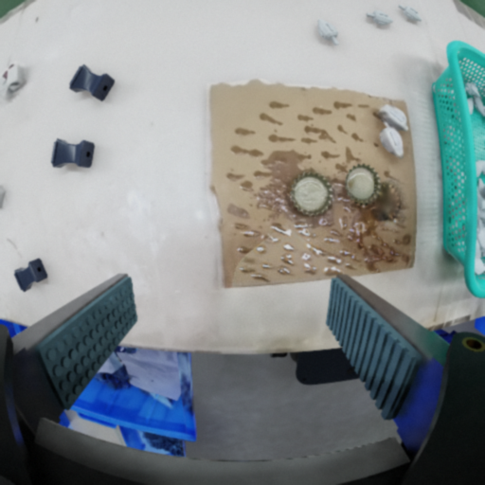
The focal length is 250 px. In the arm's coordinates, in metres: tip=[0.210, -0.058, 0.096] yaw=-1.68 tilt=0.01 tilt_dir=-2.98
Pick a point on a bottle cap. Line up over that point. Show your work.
Bottle cap: pixel (309, 188)
Spot straight below the gripper: (235, 256)
Gap right in the image: about 0.052 m
Gap up in the image: about 0.050 m
Image right, in the arm's axes = (cos(yaw), sin(yaw)) = (cos(-1.68), sin(-1.68)) = (-0.109, -0.994)
Image up, in the arm's axes = (-sin(yaw), cos(yaw)) = (0.994, -0.109)
Move = gap right * image right + gap up * image up = 0.052 * (-0.109, -0.994) + 0.050 * (0.994, -0.109) = (0.044, -0.057) m
Target = tip + move = (0.210, -0.058) + (0.044, -0.057) = (0.254, -0.115) m
Length of the move = sqrt(0.044^2 + (-0.057)^2) = 0.072 m
Lined up before the move (within 0.02 m)? 0.072 >= 0.02, so no
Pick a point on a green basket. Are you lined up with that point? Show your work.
Green basket: pixel (464, 137)
Spot straight below the gripper: (235, 256)
Gap right in the image: about 0.166 m
Gap up in the image: about 0.098 m
Image right, in the arm's axes = (cos(yaw), sin(yaw)) = (cos(-1.68), sin(-1.68)) = (-0.109, -0.994)
Image up, in the arm's axes = (-sin(yaw), cos(yaw)) = (0.994, -0.109)
Move = gap right * image right + gap up * image up = 0.166 * (-0.109, -0.994) + 0.098 * (0.994, -0.109) = (0.079, -0.176) m
Target = tip + move = (0.210, -0.058) + (0.079, -0.176) = (0.289, -0.234) m
Length of the move = sqrt(0.079^2 + (-0.176)^2) = 0.193 m
Lined up (within 0.02 m)? 0.193 >= 0.02, so no
